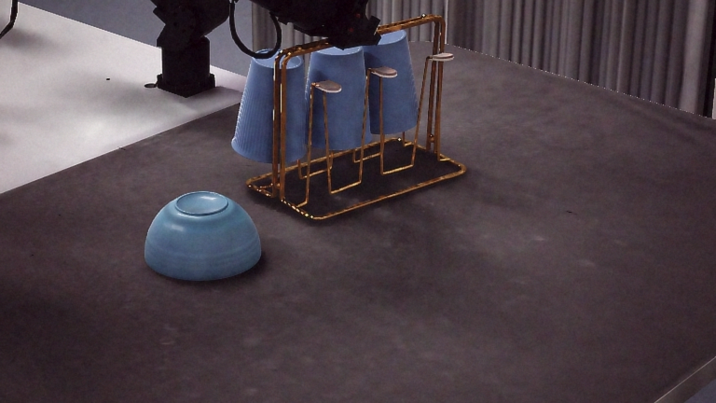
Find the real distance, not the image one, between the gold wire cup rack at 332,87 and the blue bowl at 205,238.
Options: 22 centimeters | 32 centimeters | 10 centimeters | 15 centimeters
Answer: 22 centimeters
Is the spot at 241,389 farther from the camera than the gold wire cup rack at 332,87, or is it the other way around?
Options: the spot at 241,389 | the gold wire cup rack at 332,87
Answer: the gold wire cup rack at 332,87
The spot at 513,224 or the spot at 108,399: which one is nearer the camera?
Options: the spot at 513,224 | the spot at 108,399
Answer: the spot at 108,399
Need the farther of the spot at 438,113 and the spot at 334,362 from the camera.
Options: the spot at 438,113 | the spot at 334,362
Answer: the spot at 438,113
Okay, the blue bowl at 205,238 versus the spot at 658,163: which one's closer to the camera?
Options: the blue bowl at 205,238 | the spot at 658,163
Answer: the blue bowl at 205,238
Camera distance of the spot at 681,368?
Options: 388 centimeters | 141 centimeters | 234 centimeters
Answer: 141 centimeters
